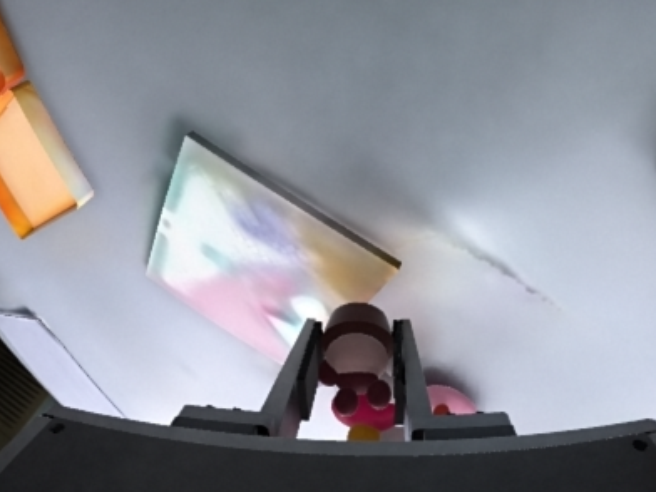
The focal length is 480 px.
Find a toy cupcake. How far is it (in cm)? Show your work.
Location: (363, 330)
Edges: (325, 358), (388, 361)
Span in the image = √((388 - 325)² + (361 - 358)²) = 63 px
Actual span ≈ 2.5 cm
Depth = focal length · actual span / span in the image = 480 · 2.5 / 63 = 19.0 cm
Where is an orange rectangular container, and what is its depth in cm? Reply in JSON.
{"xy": [7, 126], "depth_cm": 27.0}
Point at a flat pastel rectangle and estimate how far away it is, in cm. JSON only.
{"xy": [243, 233], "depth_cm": 24.6}
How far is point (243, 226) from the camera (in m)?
0.243
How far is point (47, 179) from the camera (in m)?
0.286
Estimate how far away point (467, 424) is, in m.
0.112
